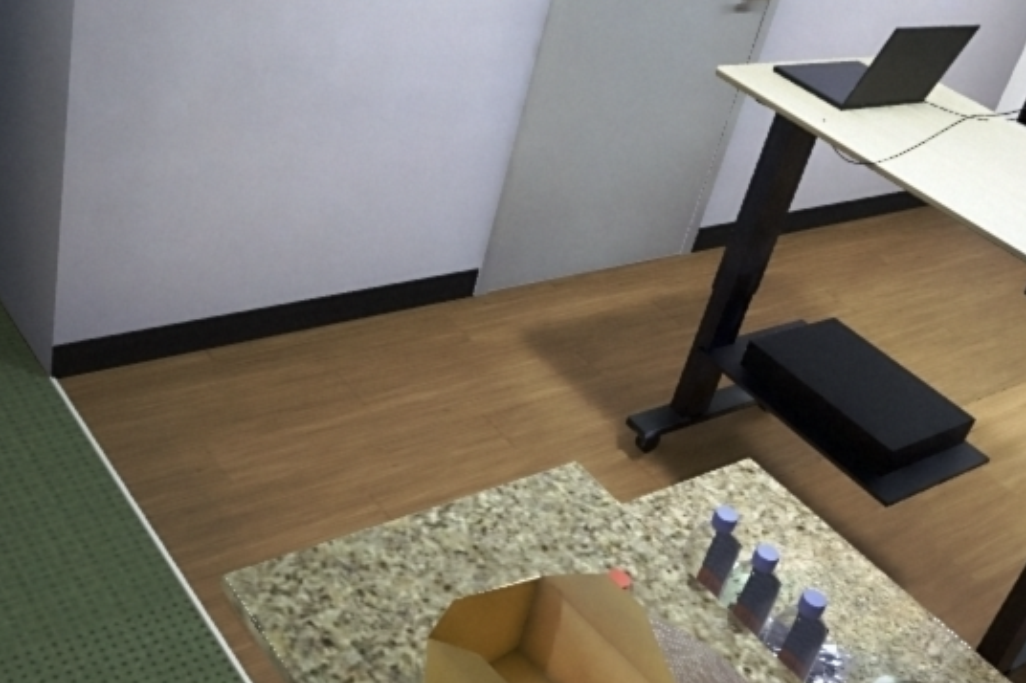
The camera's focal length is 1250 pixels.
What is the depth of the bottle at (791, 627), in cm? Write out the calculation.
Physical span ≈ 6.6 cm
Endpoints: (773, 618), (824, 644)
Span in the image = sqrt((824 - 773)^2 + (644 - 618)^2) = 57 px
Distance from the camera = focal length * physical span / span in the image = 1250 * 6.6 / 57 = 144.7 cm
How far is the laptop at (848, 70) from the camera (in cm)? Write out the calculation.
Physical span ≈ 40.8 cm
Endpoints: (783, 77), (954, 60)
Span in the image = sqrt((954 - 783)^2 + (77 - 60)^2) = 172 px
Distance from the camera = focal length * physical span / span in the image = 1250 * 40.8 / 172 = 296.5 cm
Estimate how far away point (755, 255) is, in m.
3.185
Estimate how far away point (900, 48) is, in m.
2.772
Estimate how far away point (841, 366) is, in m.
3.237
